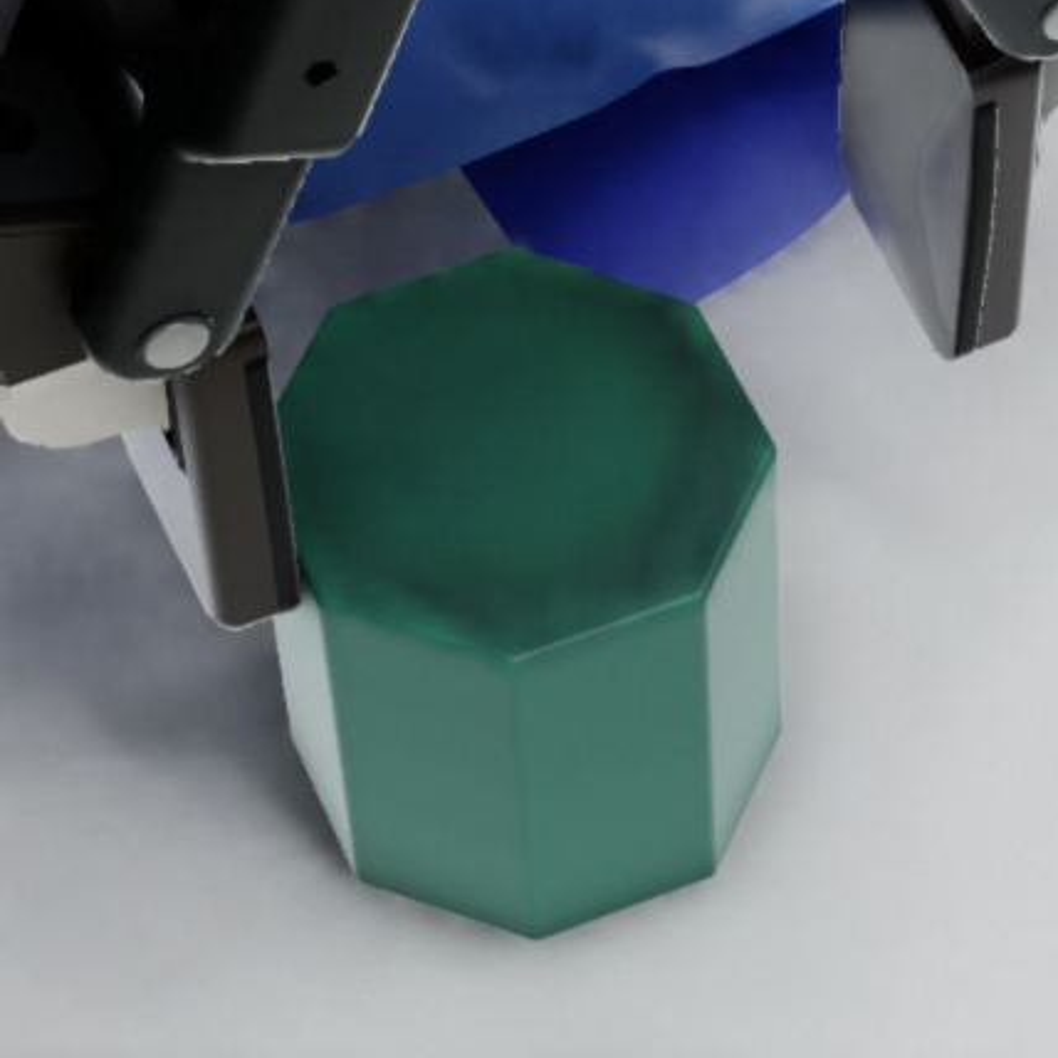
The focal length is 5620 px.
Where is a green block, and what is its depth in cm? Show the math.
Pixel: (567, 512)
Opposite edges: (519, 247), (533, 941)
Size in the image = sqrt((533 - 519)**2 + (941 - 247)**2) = 694 px
True size ~ 5.5 cm
Depth = focal length * true size / size in the image = 5620 * 5.5 / 694 = 44.5 cm
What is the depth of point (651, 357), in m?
0.435
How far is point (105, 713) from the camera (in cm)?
46.1
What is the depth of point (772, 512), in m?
0.435
